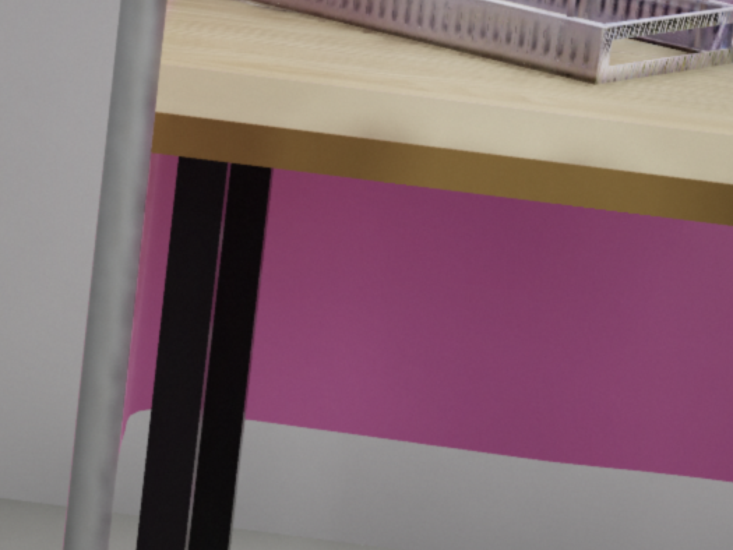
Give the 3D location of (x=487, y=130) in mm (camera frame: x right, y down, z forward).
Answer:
(73, -87, 2481)

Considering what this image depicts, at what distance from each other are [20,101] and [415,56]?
4.710 feet

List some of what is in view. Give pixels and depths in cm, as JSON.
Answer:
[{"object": "wire rack", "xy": [525, 24], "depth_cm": 269.8}]

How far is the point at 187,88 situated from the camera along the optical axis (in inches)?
98.41

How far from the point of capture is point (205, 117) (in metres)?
2.42

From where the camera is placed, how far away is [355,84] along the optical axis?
257.7cm

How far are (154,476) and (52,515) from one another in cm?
161.6

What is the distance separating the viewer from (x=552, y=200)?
241.8 centimetres

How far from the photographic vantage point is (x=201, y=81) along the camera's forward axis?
2.53m

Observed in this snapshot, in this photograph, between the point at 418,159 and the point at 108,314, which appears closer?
the point at 108,314

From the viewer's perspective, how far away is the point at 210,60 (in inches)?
102.29

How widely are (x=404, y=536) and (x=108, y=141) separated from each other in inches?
80.97

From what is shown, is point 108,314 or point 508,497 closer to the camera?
point 108,314

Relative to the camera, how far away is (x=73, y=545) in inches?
85.99

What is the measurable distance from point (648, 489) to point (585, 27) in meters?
1.52

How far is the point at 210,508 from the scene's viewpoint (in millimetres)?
3018

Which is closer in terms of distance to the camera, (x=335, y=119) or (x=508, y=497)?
(x=335, y=119)

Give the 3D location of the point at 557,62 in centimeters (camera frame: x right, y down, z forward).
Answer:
(12.5, -13.9, 268.6)
